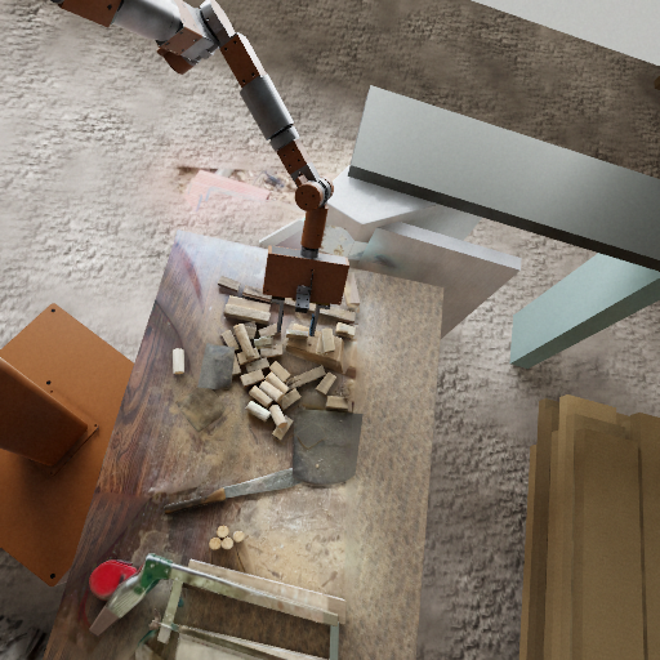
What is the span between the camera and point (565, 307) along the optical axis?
5.772ft

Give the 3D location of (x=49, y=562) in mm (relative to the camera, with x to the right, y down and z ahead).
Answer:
(-715, 594, 1299)

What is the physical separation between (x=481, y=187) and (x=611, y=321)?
0.712 meters

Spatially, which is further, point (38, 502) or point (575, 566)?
point (575, 566)

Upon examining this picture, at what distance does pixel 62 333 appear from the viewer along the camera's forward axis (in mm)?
1510

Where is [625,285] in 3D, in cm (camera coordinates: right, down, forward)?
(85.5, -12.9, 147.3)

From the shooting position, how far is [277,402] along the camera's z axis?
3.524 feet

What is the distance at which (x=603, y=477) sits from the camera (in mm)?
1603

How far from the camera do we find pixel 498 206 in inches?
47.77

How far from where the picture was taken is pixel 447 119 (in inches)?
50.56

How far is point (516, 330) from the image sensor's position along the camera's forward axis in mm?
2074

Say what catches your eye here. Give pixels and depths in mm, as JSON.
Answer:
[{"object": "hacksaw", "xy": [152, 576], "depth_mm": 878}, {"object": "dark grey sheet", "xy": [317, 451], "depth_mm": 1053}, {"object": "large wooden block", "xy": [310, 347], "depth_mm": 1114}, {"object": "long square beam", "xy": [319, 602], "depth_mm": 921}, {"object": "red tape measure", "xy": [105, 571], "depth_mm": 879}]

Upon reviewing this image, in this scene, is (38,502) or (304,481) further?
(38,502)

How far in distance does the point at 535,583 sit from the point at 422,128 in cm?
147.4

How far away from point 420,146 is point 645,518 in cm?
132.5

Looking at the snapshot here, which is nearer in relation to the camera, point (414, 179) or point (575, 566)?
point (414, 179)

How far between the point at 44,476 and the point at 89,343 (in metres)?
0.385

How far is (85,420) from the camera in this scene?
1.425m
